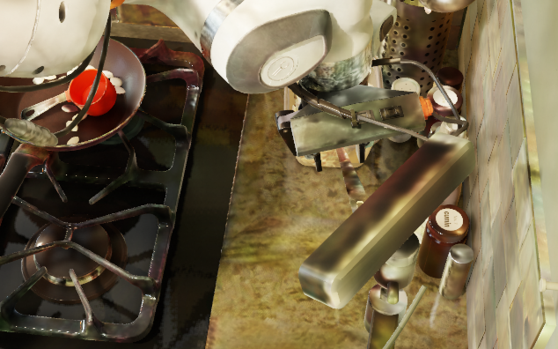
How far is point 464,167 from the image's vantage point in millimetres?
685

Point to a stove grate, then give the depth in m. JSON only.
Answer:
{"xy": [135, 175], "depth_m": 1.127}

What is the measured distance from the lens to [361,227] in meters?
0.634

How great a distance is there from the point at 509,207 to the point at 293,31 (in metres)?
0.276

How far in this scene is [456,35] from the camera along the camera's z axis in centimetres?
131.7

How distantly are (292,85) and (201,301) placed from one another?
0.981 ft

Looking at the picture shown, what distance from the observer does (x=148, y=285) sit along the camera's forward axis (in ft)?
3.329

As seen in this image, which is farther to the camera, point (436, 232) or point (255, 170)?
point (255, 170)

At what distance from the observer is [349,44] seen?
2.896ft

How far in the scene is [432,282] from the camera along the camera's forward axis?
108.1cm

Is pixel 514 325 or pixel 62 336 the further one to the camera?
pixel 62 336

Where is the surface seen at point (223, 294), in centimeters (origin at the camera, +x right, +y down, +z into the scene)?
(-6.6, 14.3, 106.5)

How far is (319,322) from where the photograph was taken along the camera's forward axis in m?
1.044

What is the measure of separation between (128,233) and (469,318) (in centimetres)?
42.5

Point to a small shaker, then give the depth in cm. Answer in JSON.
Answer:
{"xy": [458, 266], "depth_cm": 101.2}

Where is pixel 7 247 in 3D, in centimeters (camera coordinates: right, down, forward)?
(-33.2, 8.9, 109.9)

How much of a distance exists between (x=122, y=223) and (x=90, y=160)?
114 mm

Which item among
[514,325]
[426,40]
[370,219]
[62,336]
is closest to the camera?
[370,219]

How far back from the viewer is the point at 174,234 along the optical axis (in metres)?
1.115
